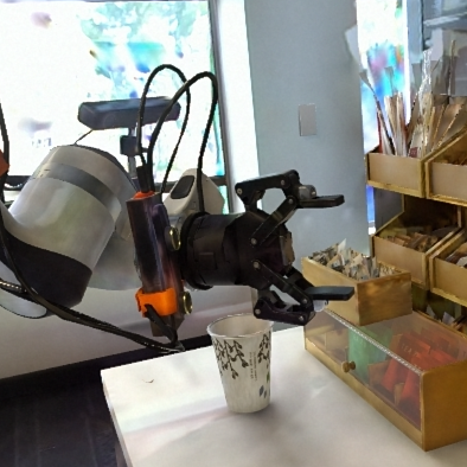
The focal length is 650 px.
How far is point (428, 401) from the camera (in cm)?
72.4
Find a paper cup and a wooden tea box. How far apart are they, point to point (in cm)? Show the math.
Paper cup: at (248, 385), depth: about 84.7 cm
Wooden tea box: at (418, 403), depth: about 73.3 cm
Offset across the image: about 20.1 cm
Depth offset = 84.7 - 73.3 = 11.4 cm
Total distance = sqrt(offset across the image^2 + depth offset^2) = sqrt(20.1^2 + 11.4^2) = 23.1 cm
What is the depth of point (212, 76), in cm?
57.6
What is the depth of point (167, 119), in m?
0.946
